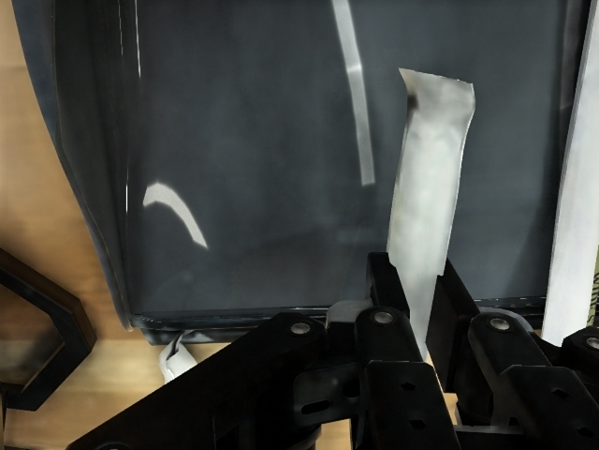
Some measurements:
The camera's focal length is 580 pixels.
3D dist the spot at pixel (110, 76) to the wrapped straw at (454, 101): 10 cm.
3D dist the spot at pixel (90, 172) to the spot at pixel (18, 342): 11 cm.
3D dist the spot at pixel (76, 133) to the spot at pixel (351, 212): 9 cm.
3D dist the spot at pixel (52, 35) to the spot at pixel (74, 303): 12 cm.
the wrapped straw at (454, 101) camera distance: 14 cm.
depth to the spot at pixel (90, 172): 16 cm.
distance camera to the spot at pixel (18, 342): 23 cm.
